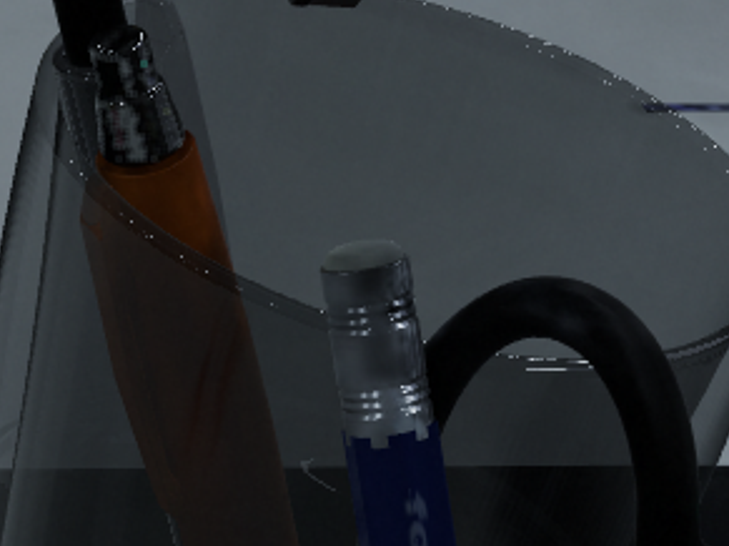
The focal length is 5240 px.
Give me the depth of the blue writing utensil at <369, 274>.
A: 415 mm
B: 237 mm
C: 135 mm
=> A
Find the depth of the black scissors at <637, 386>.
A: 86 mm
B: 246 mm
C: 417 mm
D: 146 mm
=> C
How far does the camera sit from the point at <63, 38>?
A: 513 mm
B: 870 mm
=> A
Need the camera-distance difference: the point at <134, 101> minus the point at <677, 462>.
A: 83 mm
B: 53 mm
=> A
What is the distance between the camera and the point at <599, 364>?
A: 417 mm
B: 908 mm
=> A
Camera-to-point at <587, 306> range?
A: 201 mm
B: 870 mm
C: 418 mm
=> C
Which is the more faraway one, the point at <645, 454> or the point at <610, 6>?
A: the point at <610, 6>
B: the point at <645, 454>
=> A
